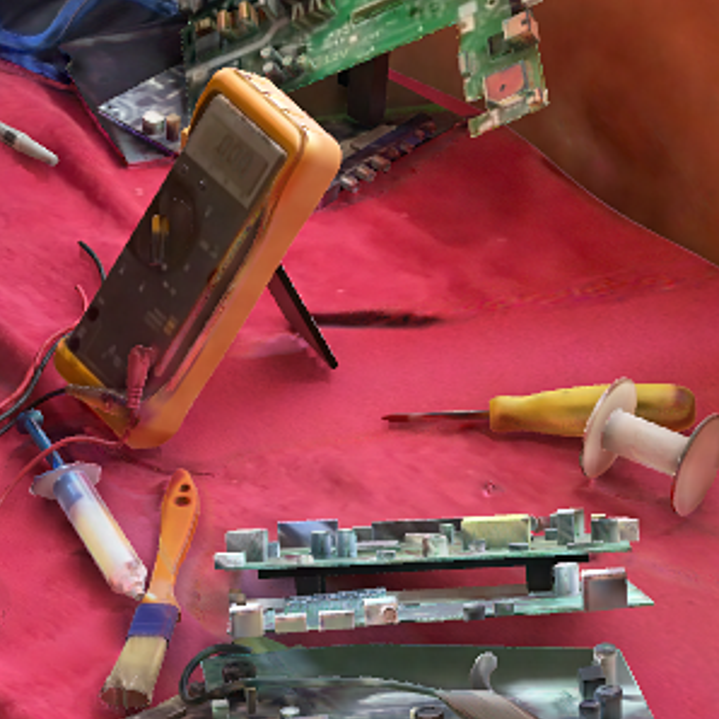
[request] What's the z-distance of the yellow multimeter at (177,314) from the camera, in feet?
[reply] 7.0
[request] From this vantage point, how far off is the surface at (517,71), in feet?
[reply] 7.5
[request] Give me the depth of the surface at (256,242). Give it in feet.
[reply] 6.9
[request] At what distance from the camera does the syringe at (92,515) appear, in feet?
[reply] 6.8
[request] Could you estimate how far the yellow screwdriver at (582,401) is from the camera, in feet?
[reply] 7.1
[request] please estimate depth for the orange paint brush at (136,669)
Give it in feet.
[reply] 6.5
